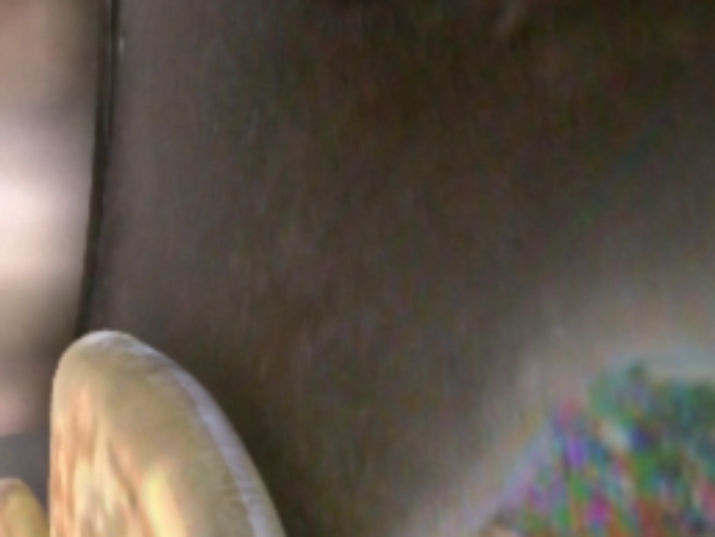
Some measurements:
what is distance between the surface at (276, 104) and the surface at (15, 237)
In m, please.
Answer: 0.112 m.
Work out how far the surface at (276, 104) is from the camera's viewpoint. In m, please.
Answer: 0.141 m.
how far the surface at (260, 45) from the surface at (527, 201)
In m, please.
Answer: 0.072 m.
Find the depth of the surface at (527, 201). In m, please.
Answer: 0.093 m.
Give the 3D distance separating the surface at (638, 95) and the surface at (440, 513). In m, please.
Answer: 0.061 m.
How far into the scene is the surface at (260, 45), counting from the camera, in m?
Answer: 0.145 m.
what depth is the surface at (143, 215) at
In m, please.
Answer: 0.198 m.
Camera distance of the surface at (638, 95), in m?
Answer: 0.079 m.
